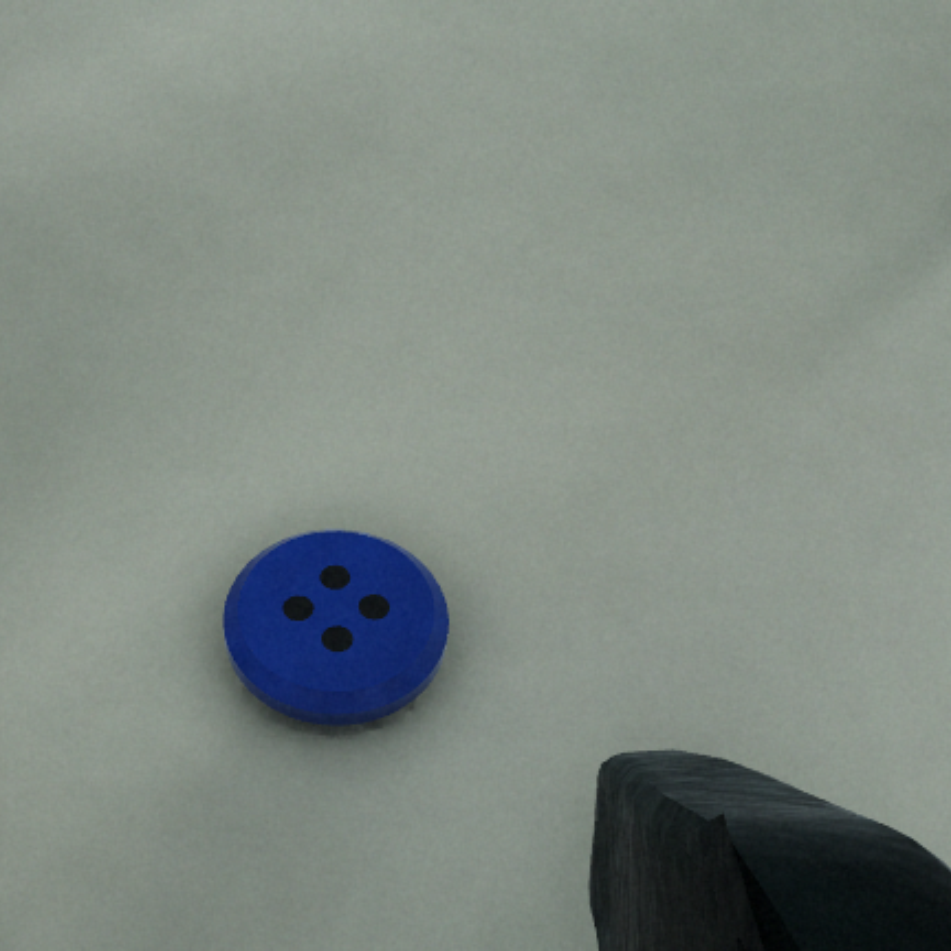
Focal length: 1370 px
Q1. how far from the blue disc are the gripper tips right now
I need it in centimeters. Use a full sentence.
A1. The Euclidean distance from the gripper fingertips to the blue disc is 5.3cm.

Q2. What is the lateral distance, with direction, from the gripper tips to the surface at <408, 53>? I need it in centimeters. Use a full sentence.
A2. The TCP must translate sideways to align with the surface at <408, 53>, by 1.7cm to the right.

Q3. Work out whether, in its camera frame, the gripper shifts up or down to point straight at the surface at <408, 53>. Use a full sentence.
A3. In image space, the end effector points at the surface at <408, 53> after moving up.

